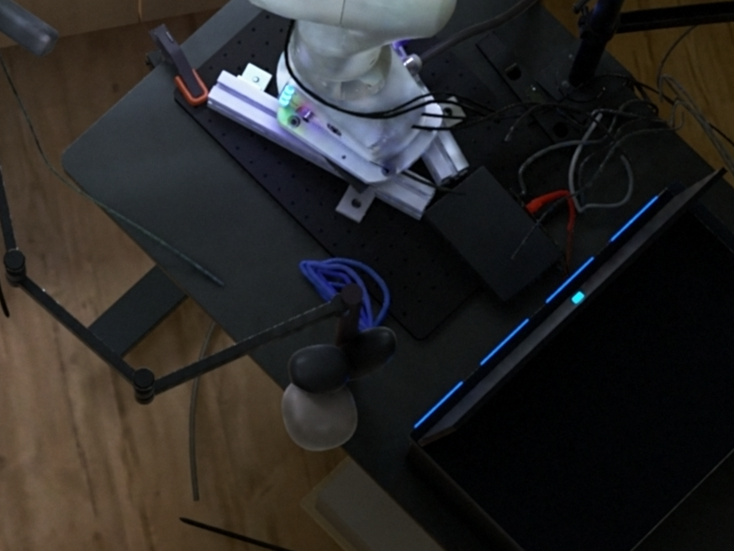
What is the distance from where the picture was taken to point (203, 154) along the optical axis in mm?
4025

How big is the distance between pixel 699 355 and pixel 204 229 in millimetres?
654

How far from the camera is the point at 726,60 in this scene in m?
4.871

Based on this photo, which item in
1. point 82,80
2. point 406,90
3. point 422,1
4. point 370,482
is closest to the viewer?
point 422,1

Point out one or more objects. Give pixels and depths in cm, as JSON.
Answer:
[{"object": "black rectangular electronics", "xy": [637, 362], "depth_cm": 383.5}]

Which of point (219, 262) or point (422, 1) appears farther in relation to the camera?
point (219, 262)

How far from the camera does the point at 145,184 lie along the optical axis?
4.009 m

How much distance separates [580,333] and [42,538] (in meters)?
1.101

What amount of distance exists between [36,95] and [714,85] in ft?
3.429

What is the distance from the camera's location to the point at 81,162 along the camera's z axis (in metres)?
4.011

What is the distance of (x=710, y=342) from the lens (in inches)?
151.45

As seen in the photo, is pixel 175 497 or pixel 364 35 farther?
pixel 175 497

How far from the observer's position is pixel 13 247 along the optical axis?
3.567m

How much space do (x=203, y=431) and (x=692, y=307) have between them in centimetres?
104.4

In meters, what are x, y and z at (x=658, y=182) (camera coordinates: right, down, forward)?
(0.378, -0.120, 4.054)

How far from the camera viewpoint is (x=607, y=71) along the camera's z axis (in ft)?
13.407

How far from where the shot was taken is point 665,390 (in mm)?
3827

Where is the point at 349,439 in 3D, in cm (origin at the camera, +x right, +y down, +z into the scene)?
(-2.2, 20.6, 393.4)
